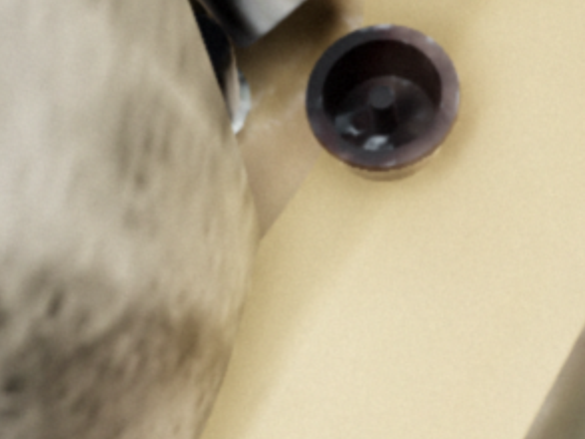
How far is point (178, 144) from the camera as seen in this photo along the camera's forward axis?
0.201 feet

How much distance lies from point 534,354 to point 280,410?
0.116 ft

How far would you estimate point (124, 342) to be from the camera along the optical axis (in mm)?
65

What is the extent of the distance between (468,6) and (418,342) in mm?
51

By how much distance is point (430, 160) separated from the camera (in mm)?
92

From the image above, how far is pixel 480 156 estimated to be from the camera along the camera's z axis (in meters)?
0.092

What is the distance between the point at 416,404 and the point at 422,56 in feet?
0.153

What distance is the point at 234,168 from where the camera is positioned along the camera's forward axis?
2.96 inches

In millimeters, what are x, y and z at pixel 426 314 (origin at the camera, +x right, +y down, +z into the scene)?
(19, 13, 88)

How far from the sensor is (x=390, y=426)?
86 millimetres

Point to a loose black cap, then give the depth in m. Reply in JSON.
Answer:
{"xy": [358, 110], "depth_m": 0.095}

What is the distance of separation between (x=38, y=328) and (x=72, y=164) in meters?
0.015

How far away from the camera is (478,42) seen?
3.78 inches

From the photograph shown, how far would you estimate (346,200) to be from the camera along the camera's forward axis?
0.094m

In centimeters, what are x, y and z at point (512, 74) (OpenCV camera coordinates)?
(3.3, -2.1, 9.4)
